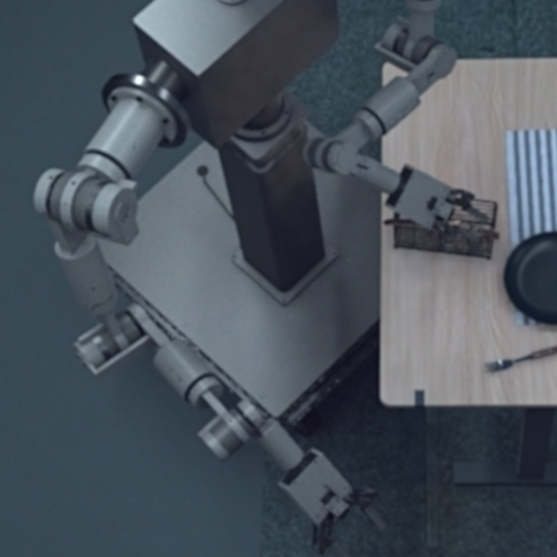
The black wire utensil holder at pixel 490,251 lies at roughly 3.58 m from the camera.
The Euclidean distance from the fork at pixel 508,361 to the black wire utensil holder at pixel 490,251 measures 0.23 m.
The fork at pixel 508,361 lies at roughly 3.54 m from the camera.
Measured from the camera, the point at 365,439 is 4.20 m away.
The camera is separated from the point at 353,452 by 4.19 m.
